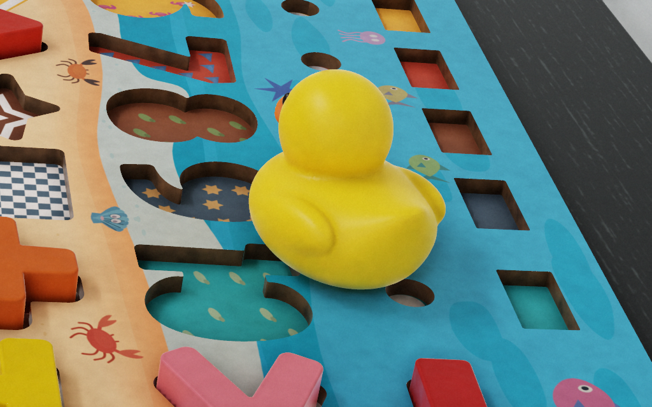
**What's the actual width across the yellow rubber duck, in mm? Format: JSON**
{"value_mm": 34}

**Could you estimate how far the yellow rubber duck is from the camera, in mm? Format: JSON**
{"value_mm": 433}

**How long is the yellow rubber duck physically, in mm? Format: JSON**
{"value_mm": 51}

